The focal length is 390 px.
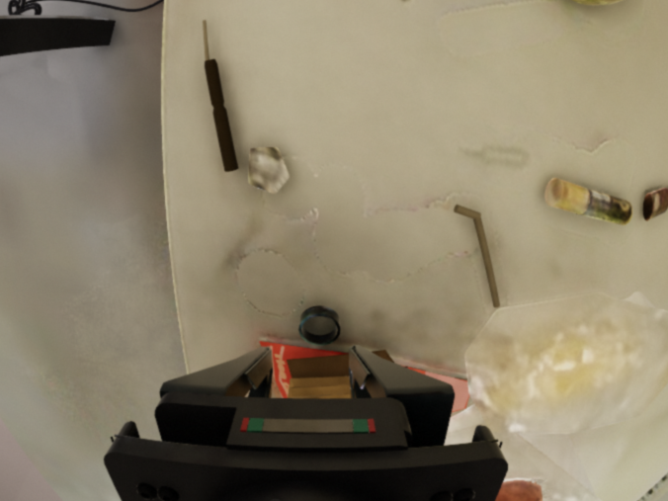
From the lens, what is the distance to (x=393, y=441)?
0.280 ft

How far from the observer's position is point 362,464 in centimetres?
8.0

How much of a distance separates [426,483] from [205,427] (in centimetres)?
6.1

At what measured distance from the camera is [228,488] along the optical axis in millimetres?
80

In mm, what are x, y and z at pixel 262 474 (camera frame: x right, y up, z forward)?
(-16, -51, 78)

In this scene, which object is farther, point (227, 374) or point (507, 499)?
point (507, 499)

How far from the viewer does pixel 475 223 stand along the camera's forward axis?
0.178 meters

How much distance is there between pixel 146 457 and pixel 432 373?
17.7 cm

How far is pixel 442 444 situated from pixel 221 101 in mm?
150

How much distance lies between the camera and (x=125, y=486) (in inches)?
3.16

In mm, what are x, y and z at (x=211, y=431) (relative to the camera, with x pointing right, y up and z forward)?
(-34, -51, 99)

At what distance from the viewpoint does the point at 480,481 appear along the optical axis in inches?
3.21

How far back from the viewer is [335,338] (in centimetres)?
20.4

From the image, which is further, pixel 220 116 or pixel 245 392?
pixel 220 116

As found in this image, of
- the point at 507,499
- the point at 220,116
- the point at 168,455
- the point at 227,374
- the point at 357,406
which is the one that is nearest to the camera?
the point at 168,455

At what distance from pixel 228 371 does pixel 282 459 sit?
0.051 metres

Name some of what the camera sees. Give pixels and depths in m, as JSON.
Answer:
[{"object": "clear bag", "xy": [553, 358], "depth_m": 0.201}, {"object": "small dark handled screwdriver", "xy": [221, 126], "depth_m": 0.152}, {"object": "small black ring", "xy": [323, 312], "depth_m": 0.198}]

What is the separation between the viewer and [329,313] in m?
0.199
